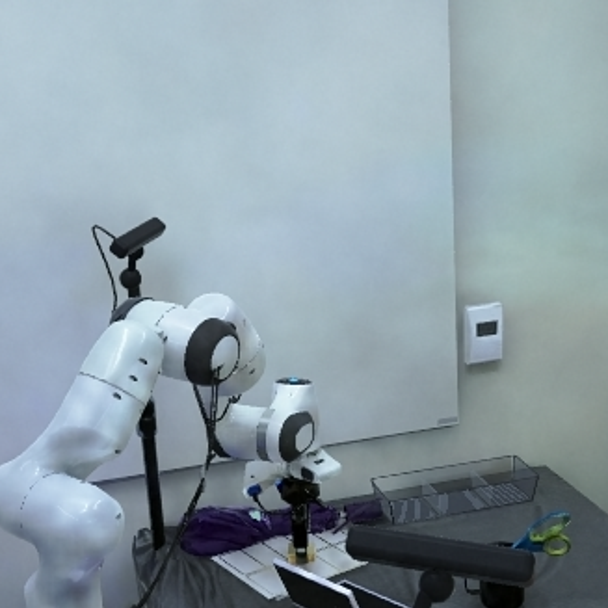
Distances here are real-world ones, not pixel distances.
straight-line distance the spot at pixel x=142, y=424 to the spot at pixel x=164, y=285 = 0.28 meters
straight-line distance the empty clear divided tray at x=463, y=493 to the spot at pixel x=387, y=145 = 0.72 meters
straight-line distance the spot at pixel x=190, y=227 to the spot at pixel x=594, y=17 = 0.91 meters
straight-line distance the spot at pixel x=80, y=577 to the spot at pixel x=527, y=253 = 1.32 meters
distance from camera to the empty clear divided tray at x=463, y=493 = 2.71 meters
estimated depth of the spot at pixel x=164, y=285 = 2.63 meters
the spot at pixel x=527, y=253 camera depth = 2.81 meters
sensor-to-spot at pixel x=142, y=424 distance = 2.55 meters
